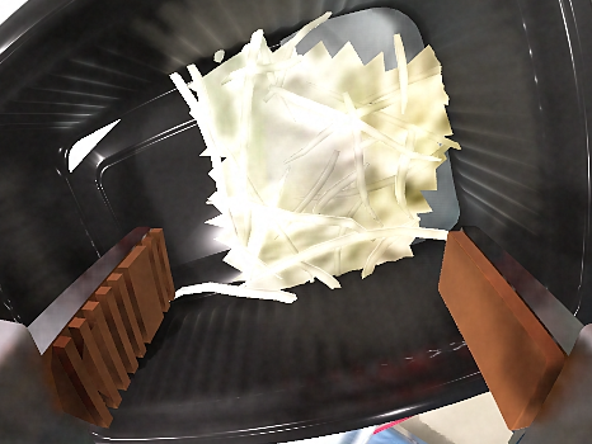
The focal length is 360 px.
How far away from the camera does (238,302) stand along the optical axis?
129 mm

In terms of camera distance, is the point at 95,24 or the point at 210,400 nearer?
the point at 95,24

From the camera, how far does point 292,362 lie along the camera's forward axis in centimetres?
10.0

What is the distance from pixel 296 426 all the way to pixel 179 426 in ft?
0.124

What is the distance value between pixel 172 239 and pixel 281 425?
0.074 meters

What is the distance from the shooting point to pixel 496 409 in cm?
138.8

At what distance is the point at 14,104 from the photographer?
69 mm

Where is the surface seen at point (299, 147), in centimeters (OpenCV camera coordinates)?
(0.1, -2.3, 10.9)

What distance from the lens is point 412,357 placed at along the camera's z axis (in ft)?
0.288

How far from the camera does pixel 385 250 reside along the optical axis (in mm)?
118

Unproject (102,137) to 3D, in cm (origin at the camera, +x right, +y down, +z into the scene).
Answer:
(-7.0, -3.0, 11.4)

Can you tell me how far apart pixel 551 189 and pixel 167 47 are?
0.100 meters

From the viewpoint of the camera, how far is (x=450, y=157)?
0.355 ft

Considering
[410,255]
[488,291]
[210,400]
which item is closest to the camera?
[488,291]

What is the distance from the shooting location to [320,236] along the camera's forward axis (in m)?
0.119

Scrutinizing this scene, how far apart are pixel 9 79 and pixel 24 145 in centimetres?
4.7

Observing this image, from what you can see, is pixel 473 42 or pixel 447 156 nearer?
pixel 473 42

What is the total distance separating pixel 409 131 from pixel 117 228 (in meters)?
0.109

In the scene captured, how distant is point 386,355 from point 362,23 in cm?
9.6

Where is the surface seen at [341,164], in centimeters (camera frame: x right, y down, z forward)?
(1.4, -1.8, 10.9)

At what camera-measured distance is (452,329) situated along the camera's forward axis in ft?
0.292

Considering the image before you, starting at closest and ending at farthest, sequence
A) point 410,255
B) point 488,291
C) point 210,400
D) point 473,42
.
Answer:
point 488,291 → point 473,42 → point 210,400 → point 410,255

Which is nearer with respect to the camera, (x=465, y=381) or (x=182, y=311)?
(x=465, y=381)
